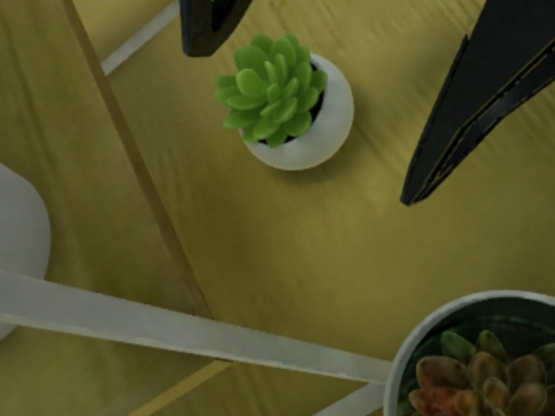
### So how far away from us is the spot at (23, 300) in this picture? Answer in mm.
The camera is 149 mm from the spot at (23, 300).

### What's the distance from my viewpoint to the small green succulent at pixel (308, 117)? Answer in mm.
344 mm or so.

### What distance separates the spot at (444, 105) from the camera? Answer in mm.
About 191 mm.

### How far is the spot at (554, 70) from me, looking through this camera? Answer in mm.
About 209 mm from the camera.

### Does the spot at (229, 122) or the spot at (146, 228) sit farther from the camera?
It's the spot at (229, 122).

